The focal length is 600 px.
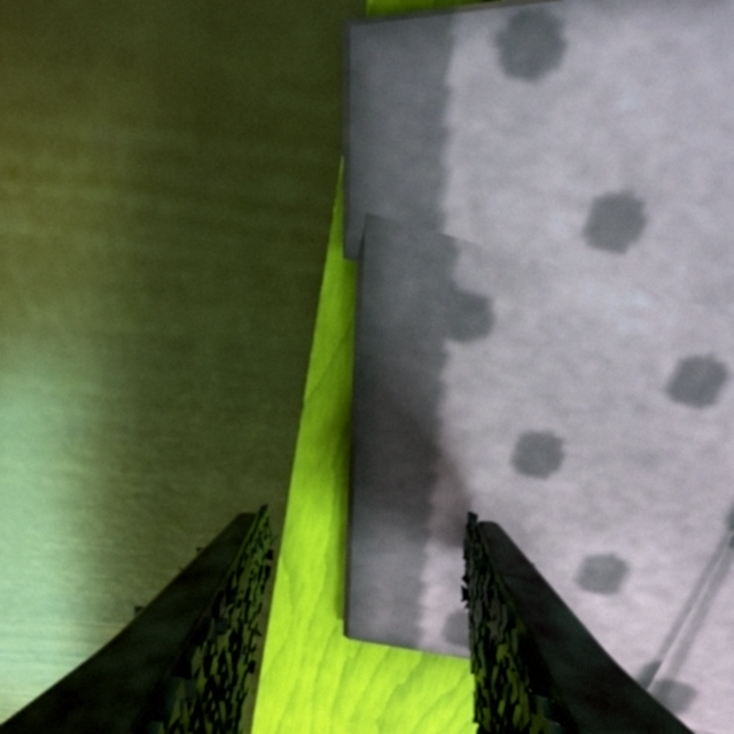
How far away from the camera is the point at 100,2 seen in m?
0.154

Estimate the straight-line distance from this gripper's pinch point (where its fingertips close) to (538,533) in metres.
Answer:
0.028

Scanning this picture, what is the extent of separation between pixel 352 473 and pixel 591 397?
1.54 inches

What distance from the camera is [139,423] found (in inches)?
7.60

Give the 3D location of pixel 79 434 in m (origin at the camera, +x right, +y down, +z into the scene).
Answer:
(-0.094, 0.022, 0.196)

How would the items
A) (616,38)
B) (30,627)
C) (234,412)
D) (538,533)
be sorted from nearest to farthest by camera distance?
(616,38) → (538,533) → (234,412) → (30,627)

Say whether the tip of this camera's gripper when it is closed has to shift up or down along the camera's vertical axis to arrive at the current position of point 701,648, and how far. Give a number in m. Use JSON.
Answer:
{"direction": "down", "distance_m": 0.023}

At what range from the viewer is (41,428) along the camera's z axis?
0.196 meters

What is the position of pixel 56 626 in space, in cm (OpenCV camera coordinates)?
(-11.5, 9.6, 22.3)

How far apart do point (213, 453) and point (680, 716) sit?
0.141m

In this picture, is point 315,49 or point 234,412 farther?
point 234,412

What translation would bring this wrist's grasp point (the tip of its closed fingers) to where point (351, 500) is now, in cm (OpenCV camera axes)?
(-0.3, -0.4, 0.1)

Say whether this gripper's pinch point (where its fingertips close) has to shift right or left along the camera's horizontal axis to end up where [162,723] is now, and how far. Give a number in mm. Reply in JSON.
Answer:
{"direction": "left", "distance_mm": 17}

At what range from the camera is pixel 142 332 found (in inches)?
7.19

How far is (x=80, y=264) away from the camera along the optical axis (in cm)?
17.7

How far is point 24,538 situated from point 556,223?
210 millimetres

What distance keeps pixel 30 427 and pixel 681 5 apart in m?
0.203

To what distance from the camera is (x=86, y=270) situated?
6.98 inches

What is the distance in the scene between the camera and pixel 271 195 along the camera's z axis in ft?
0.549

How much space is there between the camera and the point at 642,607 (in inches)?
4.03

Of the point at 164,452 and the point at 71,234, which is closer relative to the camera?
the point at 71,234

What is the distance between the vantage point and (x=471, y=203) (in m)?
0.082

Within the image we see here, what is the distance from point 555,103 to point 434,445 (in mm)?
51

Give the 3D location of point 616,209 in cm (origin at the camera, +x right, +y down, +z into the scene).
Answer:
(3.4, -2.1, 8.1)

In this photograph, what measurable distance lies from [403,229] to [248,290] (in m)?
0.101

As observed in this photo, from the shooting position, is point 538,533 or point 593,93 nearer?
point 593,93

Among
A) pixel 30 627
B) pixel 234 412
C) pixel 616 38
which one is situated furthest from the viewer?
pixel 30 627
